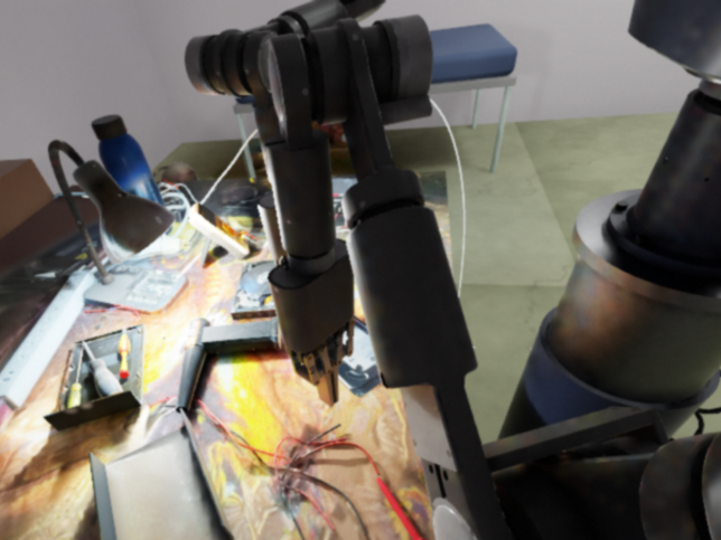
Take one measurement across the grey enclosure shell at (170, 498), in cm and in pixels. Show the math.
Physical size ≈ 12.7 cm
Edge pixels: (98, 526), (213, 483)
Size in the image = √((213 − 98)² + (526 − 483)²) = 123 px
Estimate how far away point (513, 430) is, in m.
0.606
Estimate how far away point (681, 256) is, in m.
0.335
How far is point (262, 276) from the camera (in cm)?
74.4
